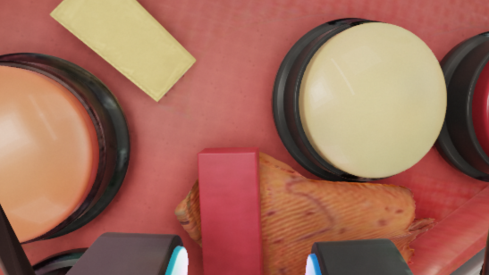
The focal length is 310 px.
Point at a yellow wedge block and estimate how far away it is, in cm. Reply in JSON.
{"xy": [100, 5], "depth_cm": 13.6}
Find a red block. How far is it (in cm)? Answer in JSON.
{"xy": [226, 213], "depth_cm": 15.0}
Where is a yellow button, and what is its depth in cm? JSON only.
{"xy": [343, 95], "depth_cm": 13.3}
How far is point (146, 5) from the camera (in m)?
0.158
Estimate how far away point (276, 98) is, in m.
0.157
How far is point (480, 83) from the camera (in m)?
0.155
